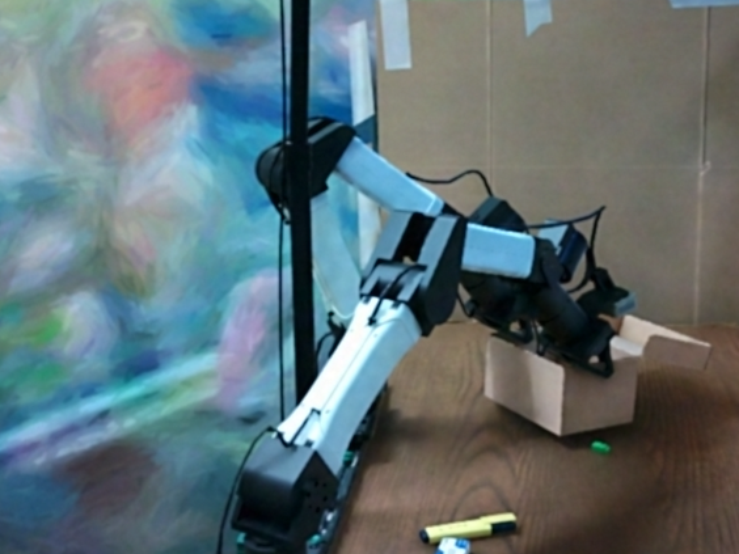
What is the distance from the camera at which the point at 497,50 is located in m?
2.035

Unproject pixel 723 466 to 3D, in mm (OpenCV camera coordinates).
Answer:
(473, 254, 1515)

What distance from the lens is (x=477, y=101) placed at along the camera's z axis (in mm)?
2062

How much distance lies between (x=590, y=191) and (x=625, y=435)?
589 mm

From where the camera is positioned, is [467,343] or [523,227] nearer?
[523,227]

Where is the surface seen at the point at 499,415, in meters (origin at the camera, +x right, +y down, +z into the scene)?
(0.195, 0.208, 1.715)

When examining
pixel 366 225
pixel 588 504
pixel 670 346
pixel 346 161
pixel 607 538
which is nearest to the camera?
pixel 607 538

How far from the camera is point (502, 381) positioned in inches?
67.11

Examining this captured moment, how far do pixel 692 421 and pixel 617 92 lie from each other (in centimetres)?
64.8

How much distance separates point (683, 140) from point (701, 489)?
786 millimetres

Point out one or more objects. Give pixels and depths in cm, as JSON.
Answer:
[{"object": "yellow highlighter", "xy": [430, 533], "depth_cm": 133.6}]

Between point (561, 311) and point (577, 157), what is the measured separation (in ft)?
2.045

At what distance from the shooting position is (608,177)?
2064 millimetres

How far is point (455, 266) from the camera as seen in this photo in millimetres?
1267

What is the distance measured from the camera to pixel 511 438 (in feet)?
5.356

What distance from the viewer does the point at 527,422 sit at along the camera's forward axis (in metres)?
1.687

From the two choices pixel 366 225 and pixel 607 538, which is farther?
pixel 366 225

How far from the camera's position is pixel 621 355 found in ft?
5.445
